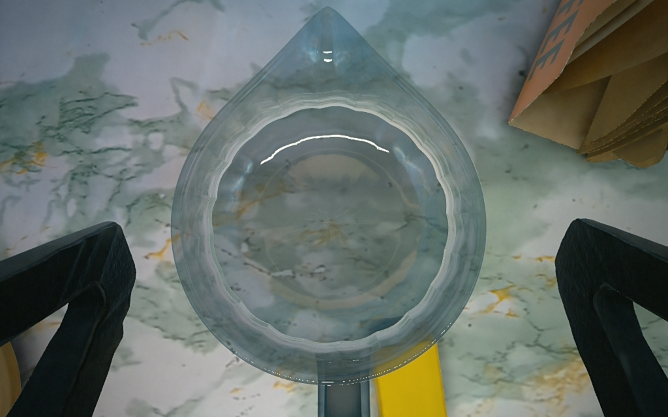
How far away along the pointing direction is the clear jug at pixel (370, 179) from the gripper fingertips, in m?
~0.097 m.
How far away is the spot at pixel (587, 71) from the hand's fingertips, in m?
~0.138 m.
How far is the spot at pixel (627, 0) from the end effector fingertips, in m?
~0.133 m.
How much does the wrist need to advance for the fingertips to be even with the spot at pixel (130, 399), in m?
~0.039 m.
hmm, the clear jug... left of my hand or right?
Right.
